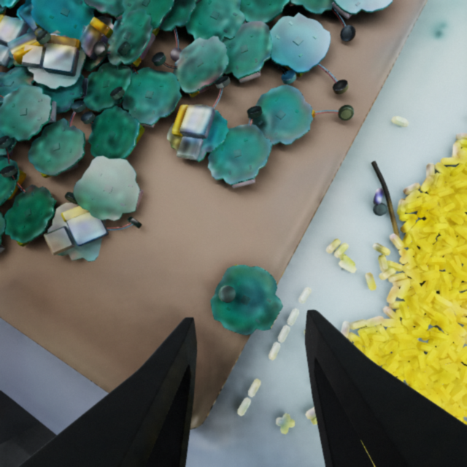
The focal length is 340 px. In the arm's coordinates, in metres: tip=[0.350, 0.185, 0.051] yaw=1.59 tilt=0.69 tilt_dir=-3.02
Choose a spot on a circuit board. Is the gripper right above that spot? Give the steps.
Circuit board: pixel (252, 290)
Where the gripper would land: (251, 326)
Gap right in the image ≈ 0.001 m
Gap up in the image ≈ 0.013 m
Image right, in the arm's axes = (cos(yaw), sin(yaw)) = (cos(1.59), sin(1.59)) = (-0.019, 1.000)
Image up, in the arm's axes = (-sin(yaw), cos(yaw)) = (-1.000, -0.019)
Move = gap right × image right + gap up × image up = 0.001 × (-0.019, 1.000) + 0.013 × (-1.000, -0.019) = (-0.013, 0.001) m
New position = tip + move = (0.350, 0.185) + (-0.013, 0.001) = (0.337, 0.186) m
Distance to move = √((-0.013)² + 0.001²) = 0.013 m
Lined up (within 0.02 m)? 0.013 < 0.02, so yes
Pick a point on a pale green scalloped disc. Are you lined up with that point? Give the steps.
Pale green scalloped disc: pixel (114, 186)
Where the gripper would land: (251, 326)
Gap right in the image ≈ -0.054 m
Gap up in the image ≈ 0.056 m
Image right, in the arm's axes = (cos(yaw), sin(yaw)) = (cos(1.59), sin(1.59)) = (-0.019, 1.000)
Image up, in the arm's axes = (-sin(yaw), cos(yaw)) = (-1.000, -0.019)
Move = gap right × image right + gap up × image up = -0.054 × (-0.019, 1.000) + 0.056 × (-1.000, -0.019) = (-0.055, -0.055) m
New position = tip + move = (0.350, 0.185) + (-0.055, -0.055) = (0.295, 0.130) m
Distance to move = √((-0.055)² + (-0.055)²) = 0.078 m
Lined up (within 0.02 m)? 0.078 ≥ 0.02, so no
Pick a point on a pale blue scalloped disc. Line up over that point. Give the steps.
Pale blue scalloped disc: pixel (301, 52)
Where the gripper would land: (251, 326)
Gap right in the image ≈ 0.024 m
Gap up in the image ≈ 0.110 m
Image right, in the arm's axes = (cos(yaw), sin(yaw)) = (cos(1.59), sin(1.59)) = (-0.019, 1.000)
Image up, in the arm's axes = (-sin(yaw), cos(yaw)) = (-1.000, -0.019)
Move = gap right × image right + gap up × image up = 0.024 × (-0.019, 1.000) + 0.110 × (-1.000, -0.019) = (-0.110, 0.022) m
New position = tip + move = (0.350, 0.185) + (-0.110, 0.022) = (0.240, 0.207) m
Distance to move = √((-0.110)² + 0.022²) = 0.112 m
Lined up already (within 0.02 m)? 0.112 ≥ 0.02, so no
